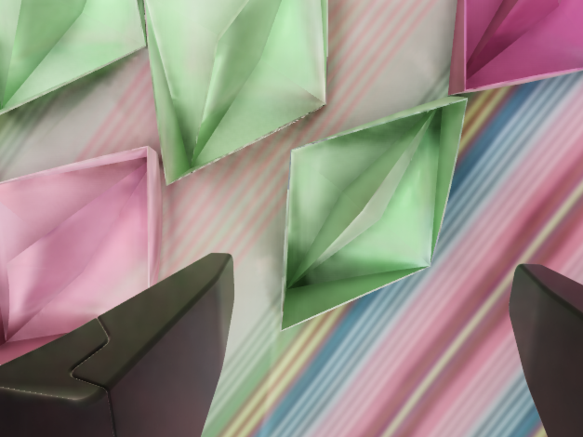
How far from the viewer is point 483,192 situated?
0.504ft

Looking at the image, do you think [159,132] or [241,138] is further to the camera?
[241,138]

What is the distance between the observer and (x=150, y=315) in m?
0.080

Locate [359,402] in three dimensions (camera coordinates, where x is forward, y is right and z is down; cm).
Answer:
(16.1, 1.8, 5.0)

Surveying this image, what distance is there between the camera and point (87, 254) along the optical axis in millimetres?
148

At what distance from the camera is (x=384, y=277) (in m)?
0.150

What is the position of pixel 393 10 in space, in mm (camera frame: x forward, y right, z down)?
(148, 26, -52)

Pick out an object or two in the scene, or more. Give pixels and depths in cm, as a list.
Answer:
- green paper boat (338, 190): 15.0 cm

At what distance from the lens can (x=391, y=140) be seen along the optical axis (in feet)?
0.490

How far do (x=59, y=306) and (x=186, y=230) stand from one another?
0.037 meters

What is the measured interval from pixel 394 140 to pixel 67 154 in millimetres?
82

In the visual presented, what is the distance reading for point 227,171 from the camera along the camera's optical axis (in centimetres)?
15.2

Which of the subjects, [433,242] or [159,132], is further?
[433,242]

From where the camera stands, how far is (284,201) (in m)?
0.154

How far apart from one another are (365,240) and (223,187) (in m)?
0.039

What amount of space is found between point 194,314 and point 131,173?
6.9 centimetres

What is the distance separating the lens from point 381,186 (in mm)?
135

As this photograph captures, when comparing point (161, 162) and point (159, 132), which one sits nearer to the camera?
point (159, 132)
